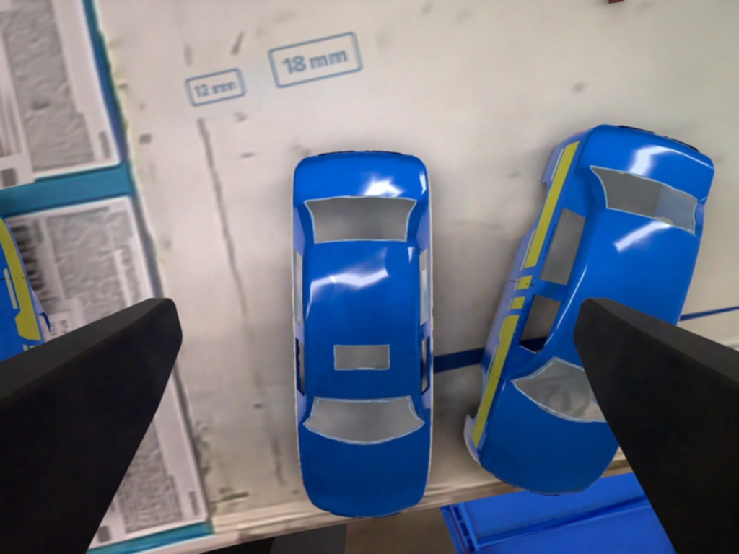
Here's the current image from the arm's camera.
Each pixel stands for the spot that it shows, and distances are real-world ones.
Please compute the straight-line distance between the spot at (729, 337) and the spot at (39, 276). Approximately 26.7 centimeters.
How much distance separates the camera from the spot at (729, 337)? Approximately 16.1 centimeters.
What depth does the camera see the spot at (496, 404) at? Approximately 13.8 centimeters.
